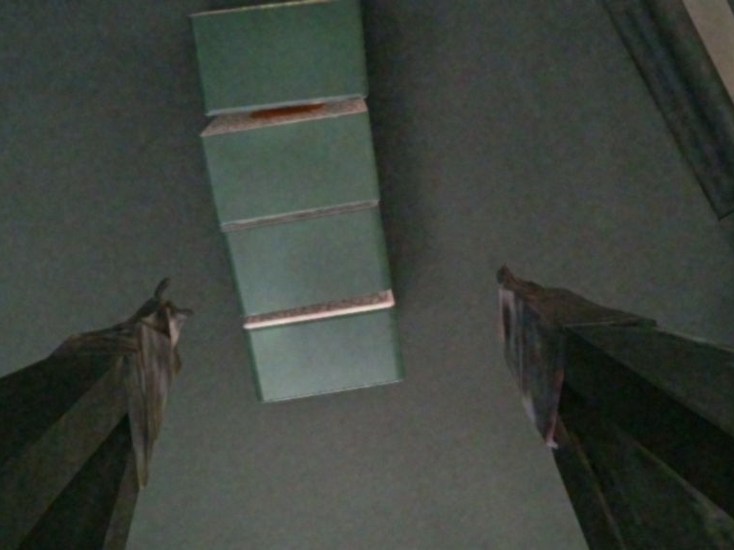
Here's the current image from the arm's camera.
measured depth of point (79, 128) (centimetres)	21.6
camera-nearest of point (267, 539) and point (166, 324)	point (166, 324)
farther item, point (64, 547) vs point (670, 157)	point (670, 157)
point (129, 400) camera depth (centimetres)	12.2
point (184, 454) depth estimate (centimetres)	24.9
